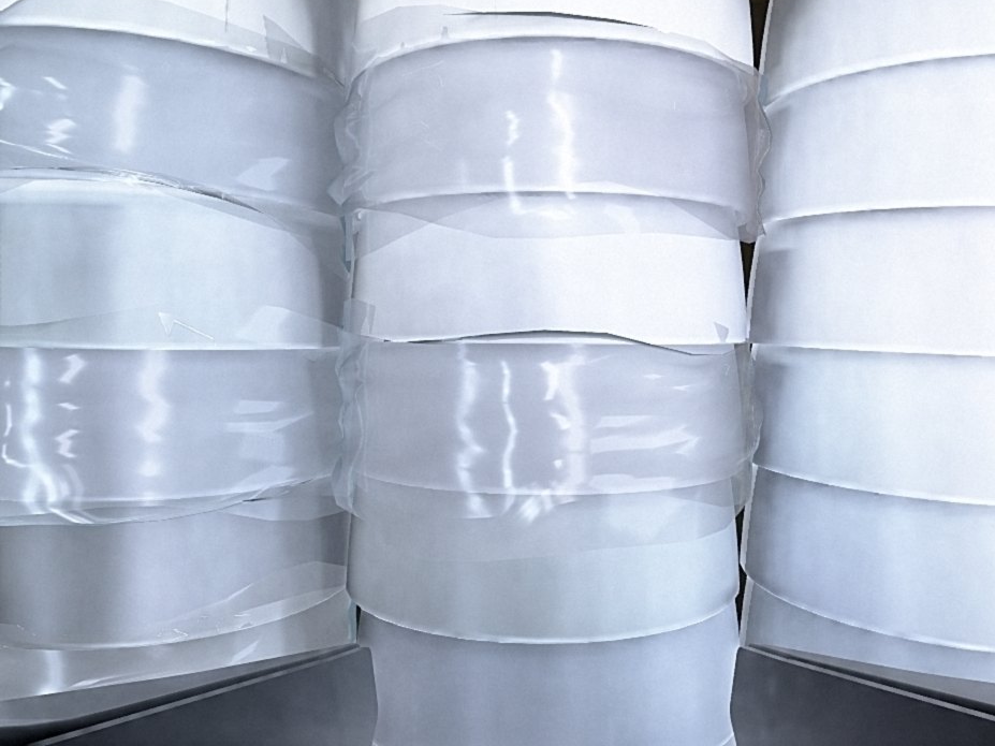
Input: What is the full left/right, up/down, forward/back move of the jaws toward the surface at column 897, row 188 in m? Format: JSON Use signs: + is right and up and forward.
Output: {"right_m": 0.085, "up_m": 0.027, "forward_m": 0.124}
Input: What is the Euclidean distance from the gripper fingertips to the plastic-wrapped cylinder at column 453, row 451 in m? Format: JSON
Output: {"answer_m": 0.094}
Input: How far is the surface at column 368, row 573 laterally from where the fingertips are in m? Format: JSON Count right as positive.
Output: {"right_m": -0.048}
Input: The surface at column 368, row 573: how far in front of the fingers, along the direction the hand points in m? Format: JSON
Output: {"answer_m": 0.095}
